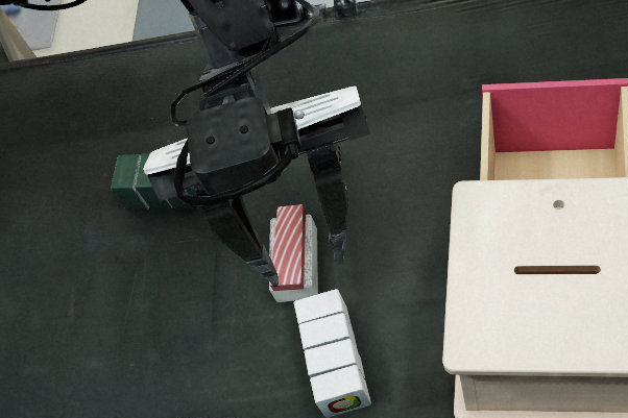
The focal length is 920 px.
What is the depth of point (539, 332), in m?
0.607
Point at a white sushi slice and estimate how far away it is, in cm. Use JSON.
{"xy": [349, 354], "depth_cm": 69.9}
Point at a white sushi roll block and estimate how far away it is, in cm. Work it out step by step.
Pixel: (325, 300)
Edge pixels: (297, 319), (346, 307)
Size in pixels = √((346 - 297)² + (319 - 307)²) = 50 px
Physical size ≈ 4.0 cm
Distance = focal length × physical size / size in pixels = 920 × 4.0 / 50 = 73.6 cm
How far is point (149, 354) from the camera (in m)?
0.768
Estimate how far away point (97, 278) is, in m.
0.809
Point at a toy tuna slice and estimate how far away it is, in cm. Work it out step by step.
Pixel: (287, 245)
Edge pixels: (273, 247), (304, 247)
Size in pixels = 304 - 273 = 31 px
Physical size ≈ 2.6 cm
Distance = focal length × physical size / size in pixels = 920 × 2.6 / 31 = 77.2 cm
